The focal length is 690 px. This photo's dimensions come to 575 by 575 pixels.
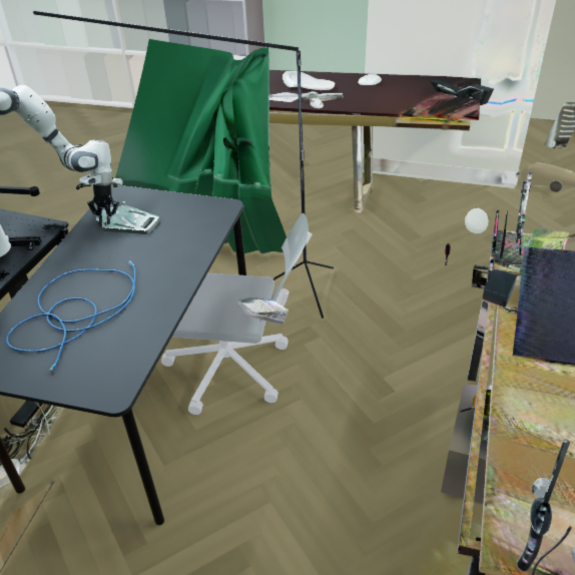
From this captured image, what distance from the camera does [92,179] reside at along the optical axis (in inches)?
114.75

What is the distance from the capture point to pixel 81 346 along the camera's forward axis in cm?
249.6

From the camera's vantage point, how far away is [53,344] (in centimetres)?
251.0

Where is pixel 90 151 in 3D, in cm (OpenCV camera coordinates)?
(-81.9, -56.4, 288.0)

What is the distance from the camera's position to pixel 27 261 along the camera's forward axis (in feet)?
9.389

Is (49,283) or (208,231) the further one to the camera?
(208,231)

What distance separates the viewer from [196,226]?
304.8 cm

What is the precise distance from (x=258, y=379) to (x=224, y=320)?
0.362 metres

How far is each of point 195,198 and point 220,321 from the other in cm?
61.0

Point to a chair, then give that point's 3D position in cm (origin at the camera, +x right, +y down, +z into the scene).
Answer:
(241, 300), at (-18.2, 5.0, 274.3)

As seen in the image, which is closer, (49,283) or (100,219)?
(49,283)

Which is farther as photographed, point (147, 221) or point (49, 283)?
point (147, 221)

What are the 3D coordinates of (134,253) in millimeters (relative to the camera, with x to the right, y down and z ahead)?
(-644, -141, 2911)

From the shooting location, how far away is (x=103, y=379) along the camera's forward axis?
2.368 metres

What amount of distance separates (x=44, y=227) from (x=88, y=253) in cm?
27.7

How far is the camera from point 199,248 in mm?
2922

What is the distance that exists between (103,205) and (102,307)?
1.820ft

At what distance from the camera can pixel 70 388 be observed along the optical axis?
7.684 feet
